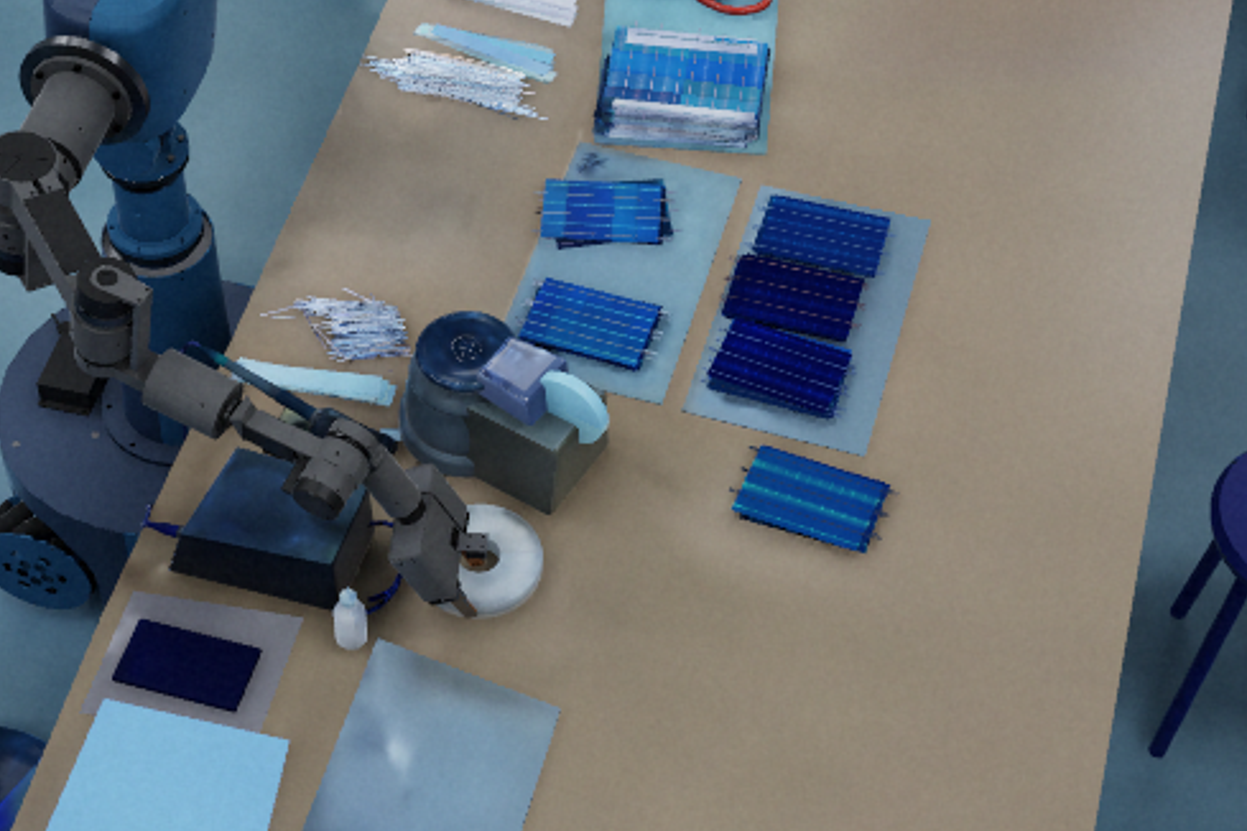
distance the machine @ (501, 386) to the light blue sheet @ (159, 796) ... 0.63 m
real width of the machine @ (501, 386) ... 0.26 m
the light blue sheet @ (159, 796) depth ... 2.88 m
